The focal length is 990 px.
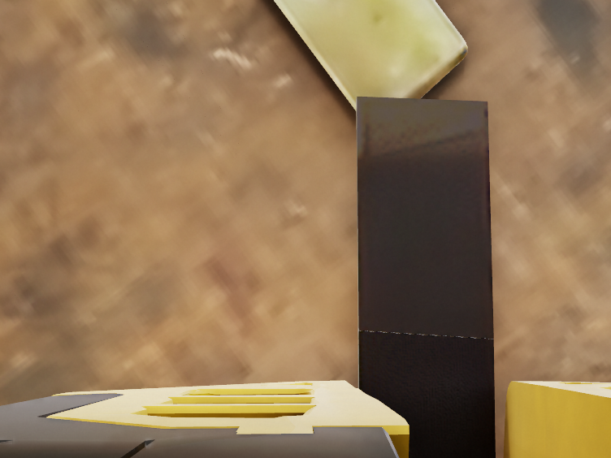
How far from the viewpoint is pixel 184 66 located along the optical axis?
147 millimetres

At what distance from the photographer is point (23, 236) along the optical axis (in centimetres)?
14.6

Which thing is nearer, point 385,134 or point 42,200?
point 385,134

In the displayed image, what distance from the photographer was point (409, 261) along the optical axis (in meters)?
0.111

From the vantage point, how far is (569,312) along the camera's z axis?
0.480 feet

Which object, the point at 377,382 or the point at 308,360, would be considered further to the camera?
the point at 308,360

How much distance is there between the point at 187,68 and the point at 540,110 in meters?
0.053

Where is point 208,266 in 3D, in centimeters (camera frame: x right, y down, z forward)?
(-1.4, 0.6, 14.6)

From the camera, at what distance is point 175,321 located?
14.6 cm

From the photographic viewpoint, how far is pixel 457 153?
4.44 inches

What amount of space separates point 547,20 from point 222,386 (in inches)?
3.26

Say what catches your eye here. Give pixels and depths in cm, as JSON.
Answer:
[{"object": "black strip", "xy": [445, 235], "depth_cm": 11.2}]

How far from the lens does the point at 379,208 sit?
0.112 m

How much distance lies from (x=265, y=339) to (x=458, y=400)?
43mm

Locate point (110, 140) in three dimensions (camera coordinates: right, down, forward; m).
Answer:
(-0.029, -0.013, 0.147)

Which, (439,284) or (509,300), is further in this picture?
(509,300)

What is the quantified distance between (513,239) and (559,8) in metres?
0.035

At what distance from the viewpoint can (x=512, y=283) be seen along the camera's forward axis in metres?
0.146
